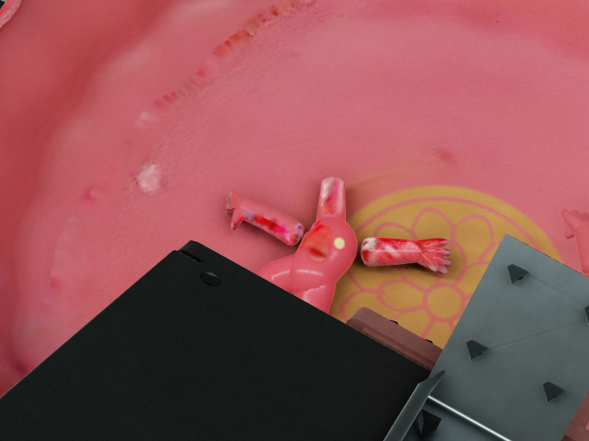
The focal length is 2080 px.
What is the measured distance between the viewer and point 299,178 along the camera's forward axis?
1.786ft

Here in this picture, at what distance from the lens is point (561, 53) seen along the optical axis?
56.4cm

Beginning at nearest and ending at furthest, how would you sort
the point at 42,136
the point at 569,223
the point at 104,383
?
the point at 104,383
the point at 569,223
the point at 42,136

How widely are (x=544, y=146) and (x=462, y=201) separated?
2.8 centimetres

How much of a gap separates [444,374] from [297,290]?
0.137 m

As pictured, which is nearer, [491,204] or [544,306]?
[544,306]

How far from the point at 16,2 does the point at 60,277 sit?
7.0 cm

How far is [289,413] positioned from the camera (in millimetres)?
371

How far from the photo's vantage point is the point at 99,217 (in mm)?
536

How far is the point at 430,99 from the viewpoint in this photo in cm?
55.6

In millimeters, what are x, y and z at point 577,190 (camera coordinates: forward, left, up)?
(547, -75, 8)

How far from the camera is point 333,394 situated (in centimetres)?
38.1

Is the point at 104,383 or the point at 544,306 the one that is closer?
the point at 104,383

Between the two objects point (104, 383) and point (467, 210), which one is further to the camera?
point (467, 210)

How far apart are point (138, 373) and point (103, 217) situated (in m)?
0.175

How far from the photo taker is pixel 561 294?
0.382 metres

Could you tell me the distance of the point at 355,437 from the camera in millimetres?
372

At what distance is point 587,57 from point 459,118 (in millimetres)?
41

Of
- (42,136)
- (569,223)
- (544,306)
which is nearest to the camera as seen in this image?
(544,306)

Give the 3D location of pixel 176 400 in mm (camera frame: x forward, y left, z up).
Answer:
(363, 21, -31)

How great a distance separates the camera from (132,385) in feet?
1.186

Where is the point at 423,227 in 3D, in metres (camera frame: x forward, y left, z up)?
(0.540, -0.034, -0.002)

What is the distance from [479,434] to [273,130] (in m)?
0.183
